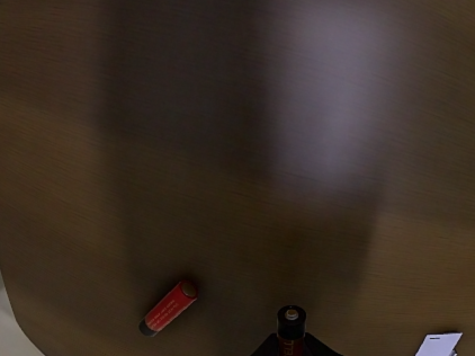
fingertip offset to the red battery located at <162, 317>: Left 5.7 cm, then up 0.2 cm, then forward 1.3 cm.
